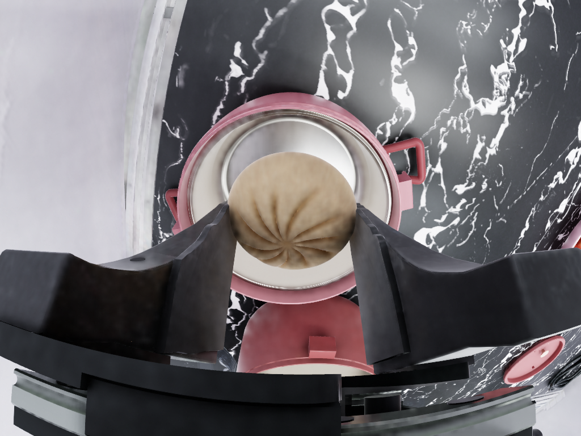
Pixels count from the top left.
will need to grip the beige round bun at (290, 208), how wide is it
Measure in centimetres.
5cm, roughly.
Which of these is closer to the viewer: the coiled black cable at (554, 380) or the beige round bun at (290, 208)?
The beige round bun, by the look of it.
